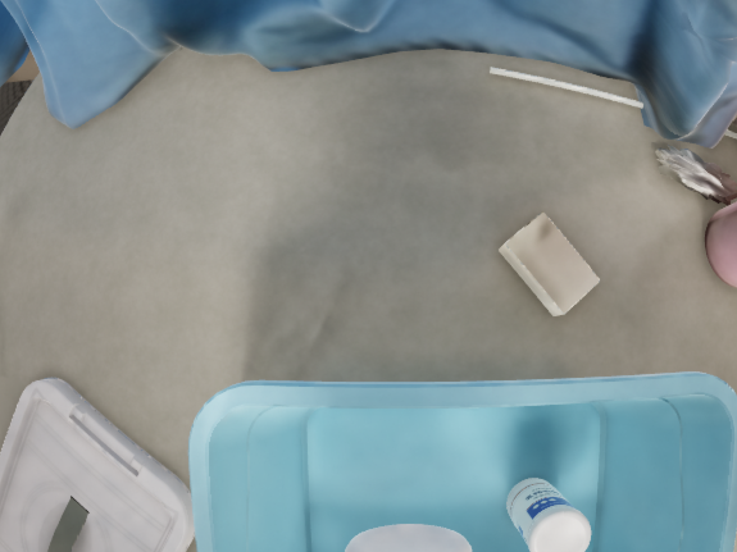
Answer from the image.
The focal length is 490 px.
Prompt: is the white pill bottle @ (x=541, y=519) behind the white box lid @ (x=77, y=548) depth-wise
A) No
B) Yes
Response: A) No

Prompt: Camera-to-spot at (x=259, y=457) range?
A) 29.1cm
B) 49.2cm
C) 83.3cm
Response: A) 29.1cm

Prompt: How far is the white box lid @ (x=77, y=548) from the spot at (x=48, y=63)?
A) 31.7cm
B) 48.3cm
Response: B) 48.3cm

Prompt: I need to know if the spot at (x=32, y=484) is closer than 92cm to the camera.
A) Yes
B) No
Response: A) Yes

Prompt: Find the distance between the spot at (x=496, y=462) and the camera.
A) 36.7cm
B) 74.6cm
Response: A) 36.7cm

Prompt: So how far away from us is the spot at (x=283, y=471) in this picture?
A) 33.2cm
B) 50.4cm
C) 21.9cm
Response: A) 33.2cm

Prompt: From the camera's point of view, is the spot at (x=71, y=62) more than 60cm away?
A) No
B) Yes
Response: A) No

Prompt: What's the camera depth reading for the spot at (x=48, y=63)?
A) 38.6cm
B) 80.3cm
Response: A) 38.6cm

